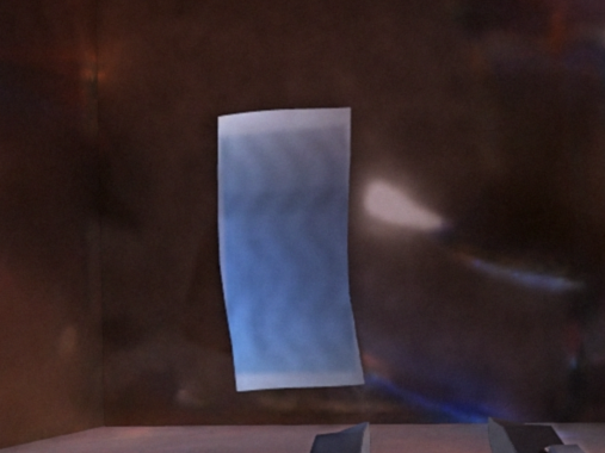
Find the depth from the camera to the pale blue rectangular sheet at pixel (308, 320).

408mm

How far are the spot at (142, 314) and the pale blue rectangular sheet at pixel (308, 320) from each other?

101mm

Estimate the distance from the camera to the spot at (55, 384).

412mm

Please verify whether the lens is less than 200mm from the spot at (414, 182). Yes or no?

no

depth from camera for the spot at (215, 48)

451mm

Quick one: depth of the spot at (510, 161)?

389mm

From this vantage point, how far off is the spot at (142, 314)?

448mm

